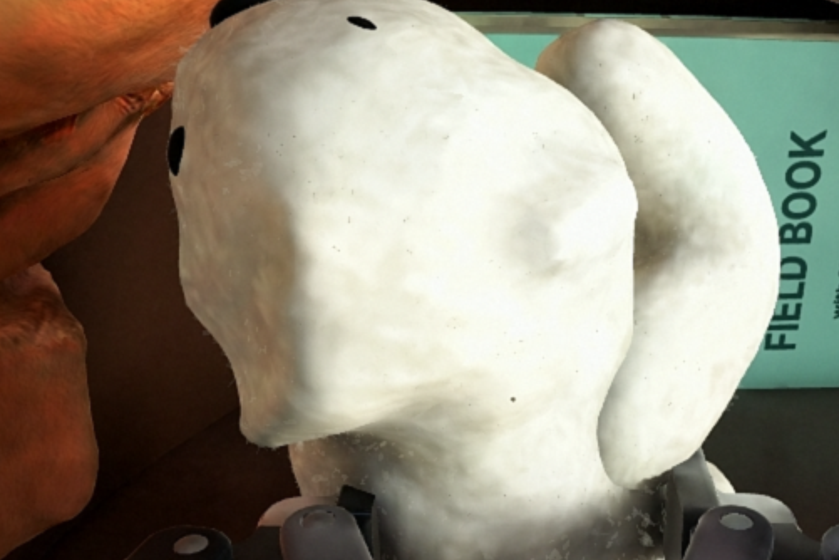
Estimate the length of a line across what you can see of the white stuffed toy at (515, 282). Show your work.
Real span: about 10.4 cm
Edge pixels: (179, 277), (780, 287)
Apparent span = sqrt((780 - 179)^2 + (287 - 277)^2) = 601 px
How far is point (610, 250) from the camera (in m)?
0.152
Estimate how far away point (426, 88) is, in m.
0.145
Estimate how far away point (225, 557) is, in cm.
15.8
